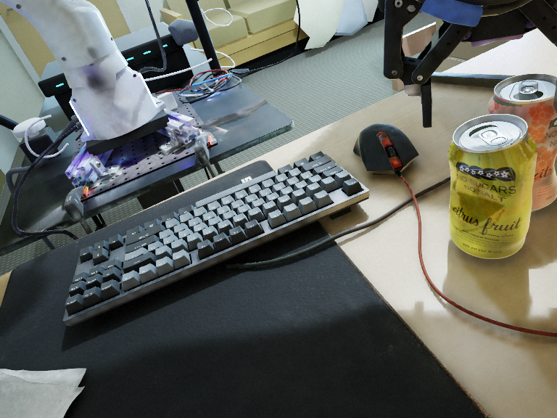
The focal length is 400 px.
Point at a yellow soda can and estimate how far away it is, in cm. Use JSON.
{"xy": [489, 214], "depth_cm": 33.1}
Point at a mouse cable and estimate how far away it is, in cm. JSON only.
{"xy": [555, 334], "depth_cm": 29.0}
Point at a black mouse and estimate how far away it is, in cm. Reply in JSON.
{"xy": [380, 151], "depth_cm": 51.9}
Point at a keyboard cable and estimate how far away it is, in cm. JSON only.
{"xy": [298, 253], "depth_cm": 43.3}
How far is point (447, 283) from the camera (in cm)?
36.3
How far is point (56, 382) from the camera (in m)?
0.386
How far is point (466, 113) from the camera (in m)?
0.589
